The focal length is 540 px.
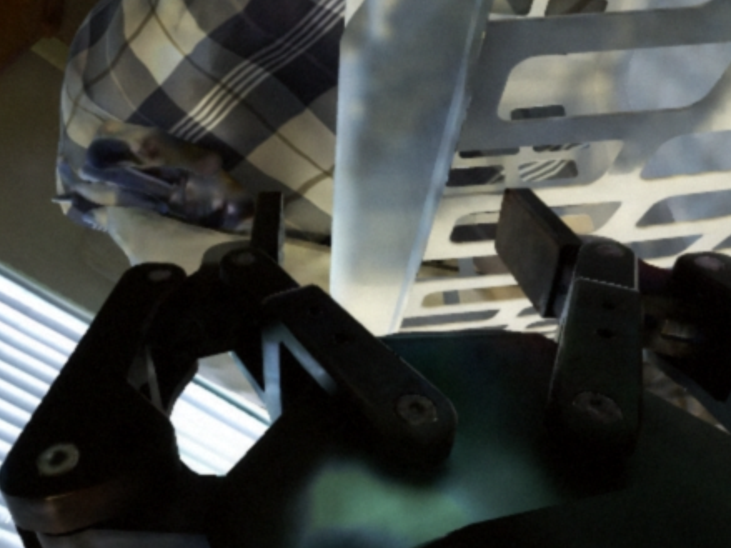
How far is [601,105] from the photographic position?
21.06 inches

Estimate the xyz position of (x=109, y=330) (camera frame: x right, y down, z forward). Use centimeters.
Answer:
(-4.7, 1.0, 9.4)

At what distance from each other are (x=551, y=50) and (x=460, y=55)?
0.04 meters

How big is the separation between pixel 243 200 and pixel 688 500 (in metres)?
0.90

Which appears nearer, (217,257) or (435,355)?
(435,355)

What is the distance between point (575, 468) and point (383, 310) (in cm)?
13.4

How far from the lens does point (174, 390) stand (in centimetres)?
11.3

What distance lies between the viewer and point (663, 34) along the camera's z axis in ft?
0.48

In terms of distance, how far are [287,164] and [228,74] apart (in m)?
0.16

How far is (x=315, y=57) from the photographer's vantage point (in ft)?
2.13

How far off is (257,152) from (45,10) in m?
1.16

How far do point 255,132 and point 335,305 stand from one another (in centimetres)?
73.4

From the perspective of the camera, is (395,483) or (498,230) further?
(498,230)

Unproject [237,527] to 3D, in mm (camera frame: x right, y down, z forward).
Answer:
(-16, 32, 68)

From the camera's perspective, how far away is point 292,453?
0.254 feet

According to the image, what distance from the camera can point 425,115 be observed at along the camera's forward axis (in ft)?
0.41

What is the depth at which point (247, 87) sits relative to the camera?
2.398ft

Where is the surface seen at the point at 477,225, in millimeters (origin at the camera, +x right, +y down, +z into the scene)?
(153, -69, 783)

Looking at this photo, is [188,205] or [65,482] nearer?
[65,482]

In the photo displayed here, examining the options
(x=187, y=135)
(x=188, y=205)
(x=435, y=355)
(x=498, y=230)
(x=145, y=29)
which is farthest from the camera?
(x=188, y=205)

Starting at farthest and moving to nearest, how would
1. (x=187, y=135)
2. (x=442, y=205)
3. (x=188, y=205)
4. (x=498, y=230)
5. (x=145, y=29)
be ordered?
1. (x=188, y=205)
2. (x=187, y=135)
3. (x=145, y=29)
4. (x=442, y=205)
5. (x=498, y=230)

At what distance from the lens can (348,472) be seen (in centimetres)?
7.5

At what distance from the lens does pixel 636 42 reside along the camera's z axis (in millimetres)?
146
